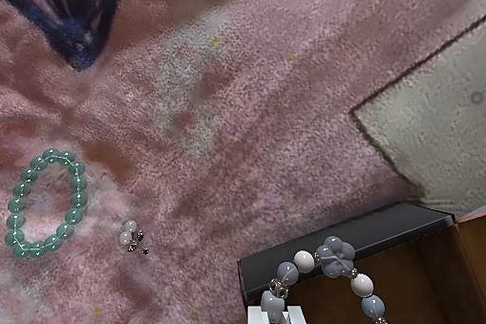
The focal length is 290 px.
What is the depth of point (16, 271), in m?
0.20
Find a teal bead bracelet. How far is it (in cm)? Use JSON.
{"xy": [75, 186], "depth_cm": 20.2}
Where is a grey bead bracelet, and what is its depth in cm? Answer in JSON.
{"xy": [273, 303], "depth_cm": 10.0}
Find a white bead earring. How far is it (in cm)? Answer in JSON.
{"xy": [126, 238], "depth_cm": 19.4}
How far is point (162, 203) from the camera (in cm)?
20.1
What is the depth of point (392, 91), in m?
0.17
